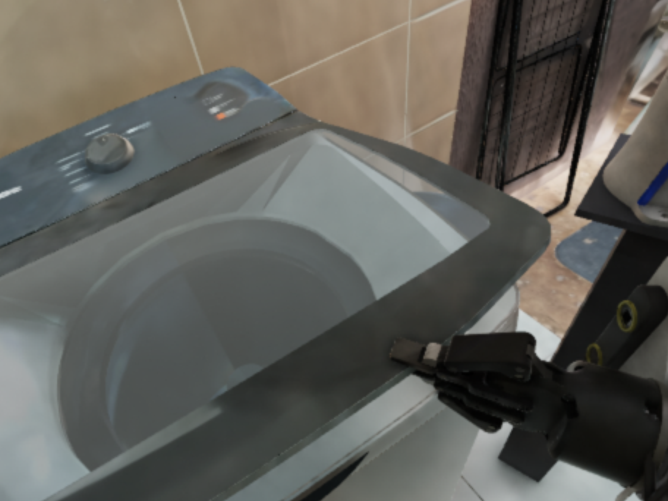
Taking depth into account, what's the distance between the grey dial at <101, 151> and the spot at <623, 484>? (Unit: mm) Spell it out.
=> seven hundred thirty-eight millimetres
Taking depth into account, what's the distance between the washing machine lid at <213, 287> and the spot at <522, 268>? (Unit: mm) Spell it out.
=> three hundred five millimetres
Taking depth into account, what's the distance between the spot at <456, 264> and the spot at <580, 412>? (Unit: mm) Spell it out.
=> one hundred seventy-one millimetres
Taking depth into account, what's the distance between the spot at <30, 10> and the spot at <380, 328>? (Unit: mm) Spell it out.
=> seven hundred seventy-one millimetres
